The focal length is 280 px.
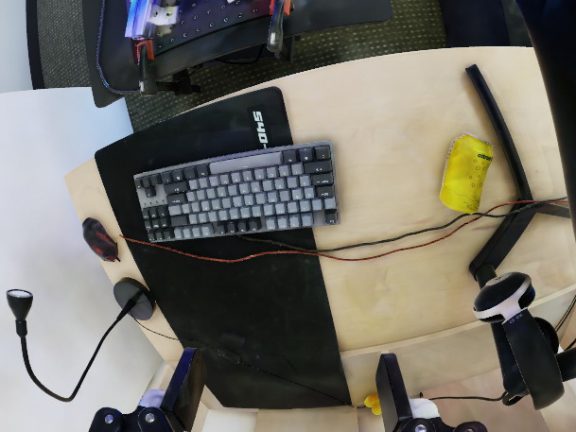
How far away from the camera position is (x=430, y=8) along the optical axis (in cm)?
83.8

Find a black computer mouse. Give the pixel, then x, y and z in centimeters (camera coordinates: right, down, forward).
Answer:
[89, 225], at (-44.4, 1.8, 51.8)

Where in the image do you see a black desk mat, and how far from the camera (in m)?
[277, 308], 0.556 m

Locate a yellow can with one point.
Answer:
[463,175]

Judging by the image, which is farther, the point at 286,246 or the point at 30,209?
the point at 30,209

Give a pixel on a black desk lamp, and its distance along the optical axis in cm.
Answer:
(138, 306), 59.4 cm

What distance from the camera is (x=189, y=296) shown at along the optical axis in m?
0.575

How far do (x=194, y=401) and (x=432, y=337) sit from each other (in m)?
0.598

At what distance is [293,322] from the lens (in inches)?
22.31

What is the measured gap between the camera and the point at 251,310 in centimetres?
56.7

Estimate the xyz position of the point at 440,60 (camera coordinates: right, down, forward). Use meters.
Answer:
(0.230, -0.246, 0.343)

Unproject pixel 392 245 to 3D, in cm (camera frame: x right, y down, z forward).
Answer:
(18.6, 5.2, 47.3)

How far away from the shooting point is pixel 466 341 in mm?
526

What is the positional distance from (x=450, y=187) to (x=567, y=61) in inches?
10.04

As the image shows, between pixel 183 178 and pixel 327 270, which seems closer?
pixel 183 178

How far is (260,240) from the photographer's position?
1.609 ft

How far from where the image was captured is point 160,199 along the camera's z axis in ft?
1.537

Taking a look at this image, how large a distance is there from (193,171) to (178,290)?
0.288m

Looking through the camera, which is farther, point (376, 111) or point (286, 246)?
point (286, 246)

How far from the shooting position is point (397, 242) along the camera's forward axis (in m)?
0.470

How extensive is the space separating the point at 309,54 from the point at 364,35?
0.238 metres
